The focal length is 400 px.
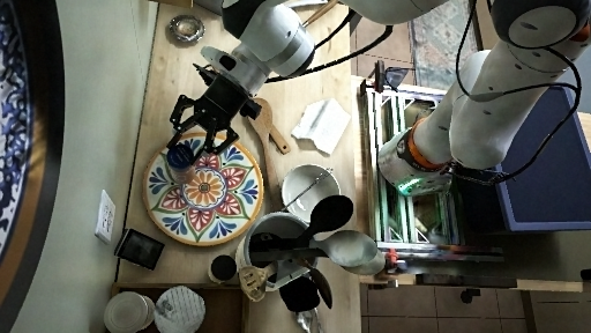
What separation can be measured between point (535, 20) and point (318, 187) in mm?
611

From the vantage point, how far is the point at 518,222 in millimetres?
989

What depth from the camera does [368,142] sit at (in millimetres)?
1120

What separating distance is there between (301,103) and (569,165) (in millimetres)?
755

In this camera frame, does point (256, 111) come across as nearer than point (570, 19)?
No

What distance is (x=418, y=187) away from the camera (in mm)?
1081

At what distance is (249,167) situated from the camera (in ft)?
3.108

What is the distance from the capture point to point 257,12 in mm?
631

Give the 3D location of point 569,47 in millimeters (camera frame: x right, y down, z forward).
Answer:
(381, -164, 553)

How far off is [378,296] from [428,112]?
1.026m

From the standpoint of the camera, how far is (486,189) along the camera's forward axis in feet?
3.477

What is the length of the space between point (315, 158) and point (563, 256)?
32.10 inches

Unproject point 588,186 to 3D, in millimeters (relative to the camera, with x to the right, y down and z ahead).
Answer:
(797, 55, 1085)

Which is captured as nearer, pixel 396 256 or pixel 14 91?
pixel 14 91

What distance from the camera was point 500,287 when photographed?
3.529 feet

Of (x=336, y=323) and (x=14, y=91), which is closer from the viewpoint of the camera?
(x=14, y=91)

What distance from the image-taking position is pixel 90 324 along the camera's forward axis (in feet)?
2.067
